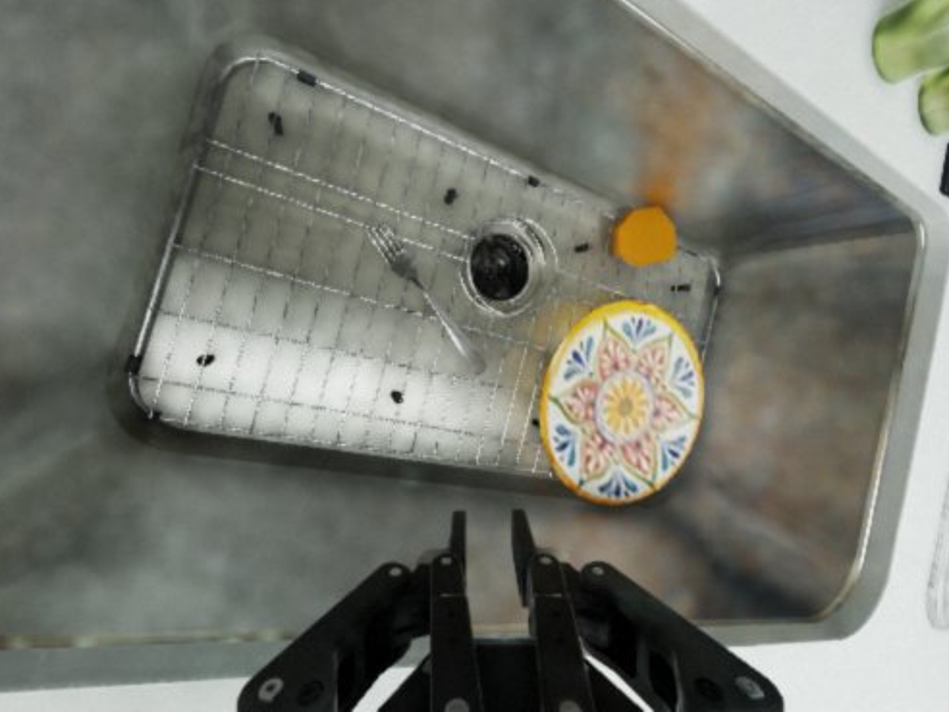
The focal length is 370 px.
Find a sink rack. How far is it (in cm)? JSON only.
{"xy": [398, 400], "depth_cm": 40.3}
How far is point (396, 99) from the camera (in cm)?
40.6
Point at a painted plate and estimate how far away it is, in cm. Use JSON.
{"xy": [604, 444], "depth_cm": 49.4}
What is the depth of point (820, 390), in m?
0.438
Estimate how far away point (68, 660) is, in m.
0.155
